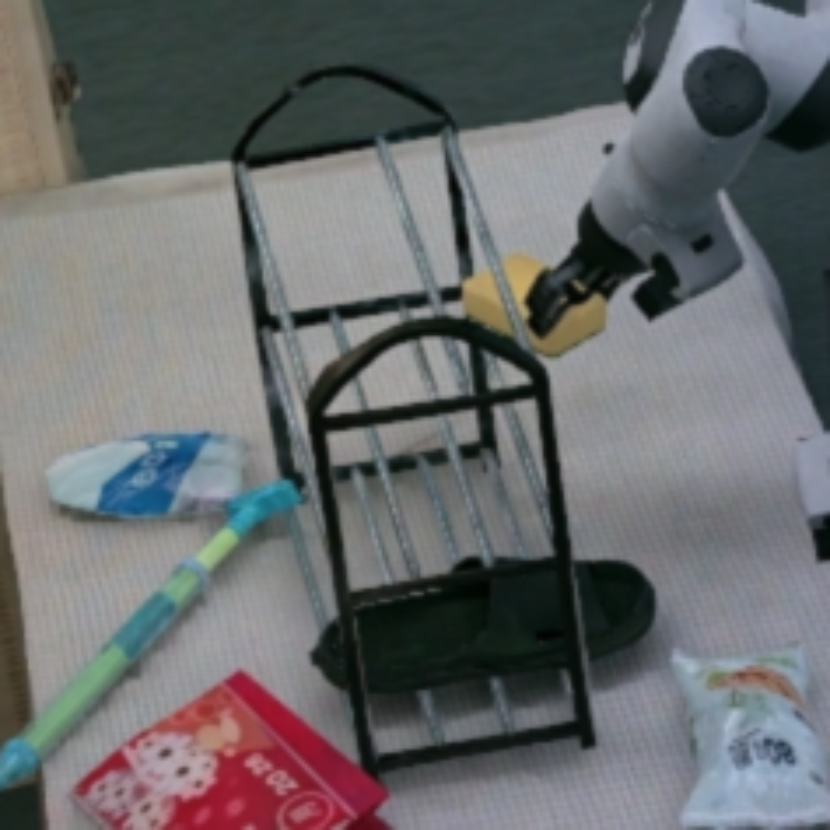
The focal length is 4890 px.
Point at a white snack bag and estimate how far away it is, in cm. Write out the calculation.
Location: (744, 751)
Edge pixels: (690, 743), (815, 728)
Size in pixels = √((815 - 690)² + (743 - 728)²) = 126 px
Actual size ≈ 9.7 cm
Distance = focal length × actual size / size in pixels = 4890 × 9.7 / 126 = 376.5 cm
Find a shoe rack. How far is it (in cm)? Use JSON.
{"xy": [446, 323], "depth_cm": 361.3}
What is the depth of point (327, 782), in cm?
377.3
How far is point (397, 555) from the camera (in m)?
4.086
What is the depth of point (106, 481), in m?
4.185
